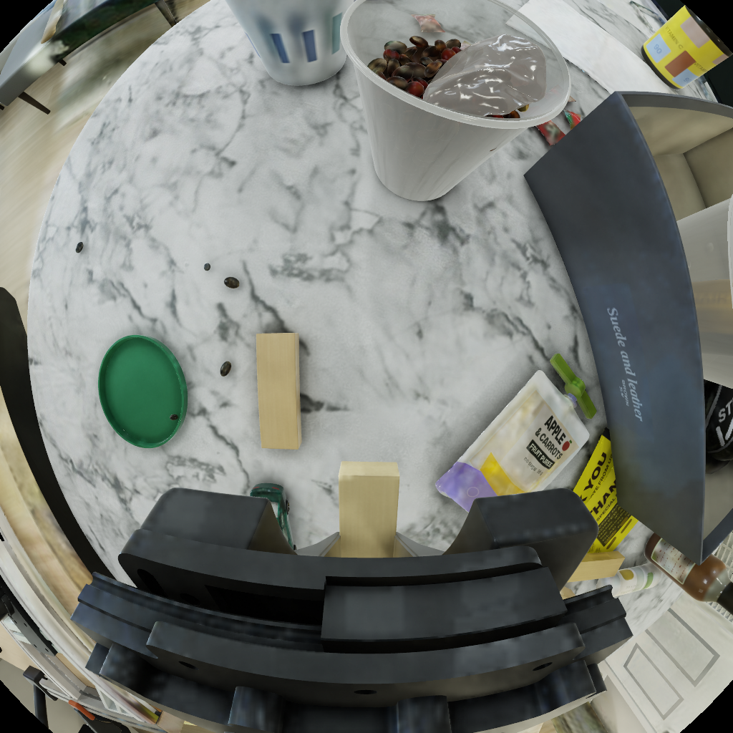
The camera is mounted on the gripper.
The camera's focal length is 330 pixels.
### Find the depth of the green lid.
around 0.210 m

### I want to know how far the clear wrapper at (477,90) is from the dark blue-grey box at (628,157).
around 0.085 m

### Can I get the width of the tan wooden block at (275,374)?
around 0.027 m

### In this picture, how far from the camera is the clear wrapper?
around 0.097 m

